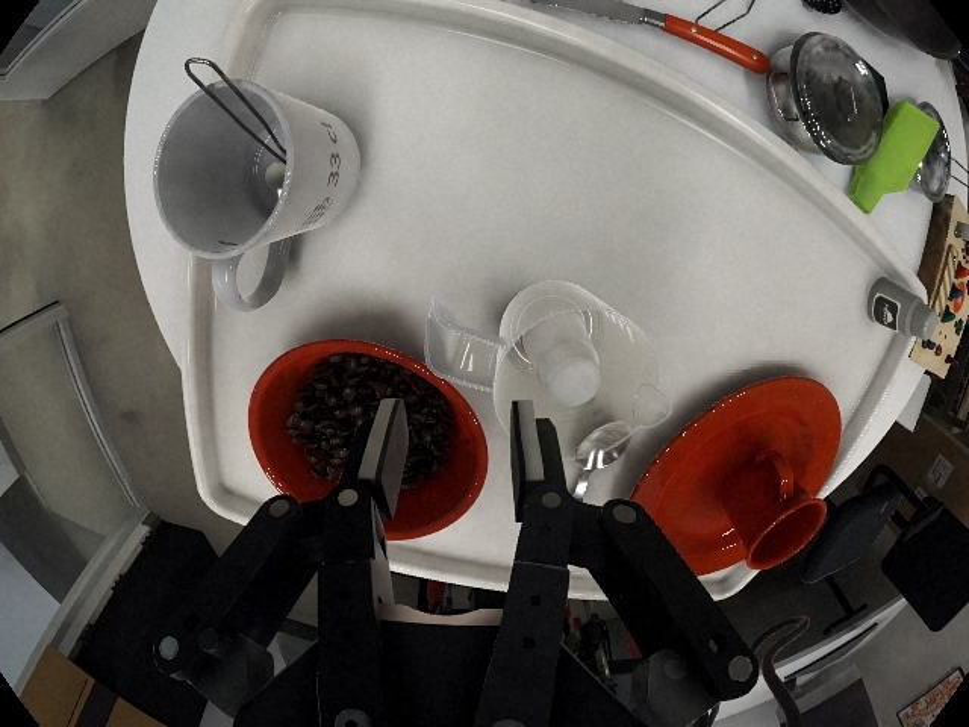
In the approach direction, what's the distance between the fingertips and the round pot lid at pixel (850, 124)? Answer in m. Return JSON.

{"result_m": 0.118}

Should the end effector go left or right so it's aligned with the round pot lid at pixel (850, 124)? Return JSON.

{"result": "right"}

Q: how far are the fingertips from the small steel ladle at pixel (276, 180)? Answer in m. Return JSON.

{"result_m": 0.187}

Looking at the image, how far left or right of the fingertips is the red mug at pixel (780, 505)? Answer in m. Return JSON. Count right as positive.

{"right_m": 0.258}

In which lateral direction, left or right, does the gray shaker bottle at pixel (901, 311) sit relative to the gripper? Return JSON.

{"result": "right"}

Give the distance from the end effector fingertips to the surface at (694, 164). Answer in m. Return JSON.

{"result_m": 0.220}

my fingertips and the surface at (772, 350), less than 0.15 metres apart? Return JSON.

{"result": false}

